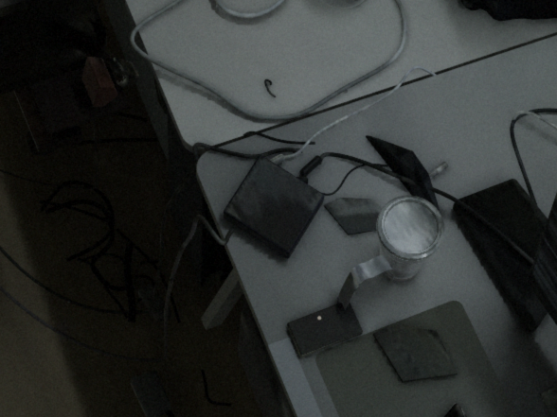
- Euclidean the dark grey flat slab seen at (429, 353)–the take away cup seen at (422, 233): 0.19 m
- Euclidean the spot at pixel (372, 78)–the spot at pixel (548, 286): 0.50 m
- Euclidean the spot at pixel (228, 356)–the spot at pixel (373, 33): 0.83 m
